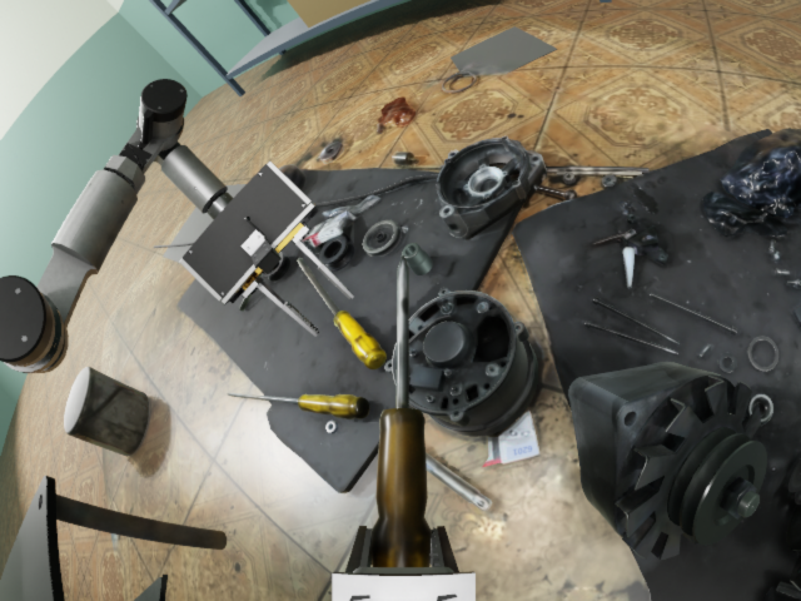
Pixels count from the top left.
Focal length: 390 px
1. What forward advance puts the fingertips level with the metal cooling fan @ x=665, y=531?
The metal cooling fan @ x=665, y=531: 2.8 cm.
2. Is the metal cooling fan @ x=665, y=531 positioned to the left or right of the gripper in this frame?
Right, as far as I can tell.
3. Is the small white packet @ x=526, y=447 left or right of the gripper, and by how much?
Roughly 12.0 cm right for the small white packet @ x=526, y=447.
